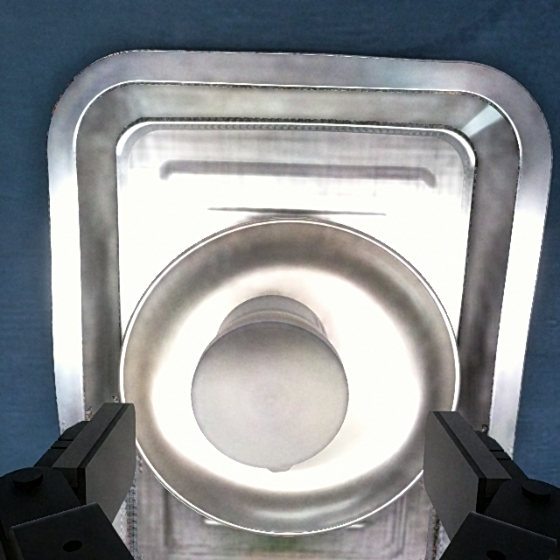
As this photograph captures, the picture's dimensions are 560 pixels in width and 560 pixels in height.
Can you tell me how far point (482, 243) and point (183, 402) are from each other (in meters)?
0.141

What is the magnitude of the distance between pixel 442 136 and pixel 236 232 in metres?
0.089

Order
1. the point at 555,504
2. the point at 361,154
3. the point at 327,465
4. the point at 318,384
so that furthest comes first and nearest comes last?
the point at 327,465
the point at 361,154
the point at 318,384
the point at 555,504

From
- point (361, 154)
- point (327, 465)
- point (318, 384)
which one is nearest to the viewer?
point (318, 384)

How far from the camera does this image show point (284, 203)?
0.226 metres

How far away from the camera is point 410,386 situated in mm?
241

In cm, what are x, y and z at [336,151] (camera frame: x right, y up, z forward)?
(2.2, 5.1, 22.2)

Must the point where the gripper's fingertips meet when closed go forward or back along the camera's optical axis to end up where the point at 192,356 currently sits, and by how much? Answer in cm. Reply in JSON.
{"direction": "forward", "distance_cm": 8.9}

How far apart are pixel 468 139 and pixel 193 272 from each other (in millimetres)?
120

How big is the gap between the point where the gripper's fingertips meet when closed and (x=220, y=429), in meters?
0.047

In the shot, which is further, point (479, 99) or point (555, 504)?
point (479, 99)

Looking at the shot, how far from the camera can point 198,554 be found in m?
0.263

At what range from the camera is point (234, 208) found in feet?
0.743

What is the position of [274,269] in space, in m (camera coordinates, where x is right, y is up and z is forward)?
(-0.002, 0.004, 0.230)

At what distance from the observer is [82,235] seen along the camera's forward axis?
21.6cm

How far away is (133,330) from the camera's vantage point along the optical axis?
22.3 centimetres

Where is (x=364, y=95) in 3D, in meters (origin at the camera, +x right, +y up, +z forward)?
(0.031, 0.067, 0.205)

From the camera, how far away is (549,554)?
0.077 meters

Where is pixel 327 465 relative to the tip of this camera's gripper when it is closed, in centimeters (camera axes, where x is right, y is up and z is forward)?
(2.1, -4.1, 10.1)

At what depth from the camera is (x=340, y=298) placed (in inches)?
9.18

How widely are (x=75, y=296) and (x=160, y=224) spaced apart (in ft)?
0.143

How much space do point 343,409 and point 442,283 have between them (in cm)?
7.7

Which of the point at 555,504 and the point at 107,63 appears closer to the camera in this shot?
the point at 555,504

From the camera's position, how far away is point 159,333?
0.764 ft

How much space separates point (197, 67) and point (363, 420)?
15.9 cm

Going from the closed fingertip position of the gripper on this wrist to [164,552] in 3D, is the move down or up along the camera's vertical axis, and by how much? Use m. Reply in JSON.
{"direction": "down", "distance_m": 0.086}

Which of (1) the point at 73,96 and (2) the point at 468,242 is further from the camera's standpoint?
(2) the point at 468,242
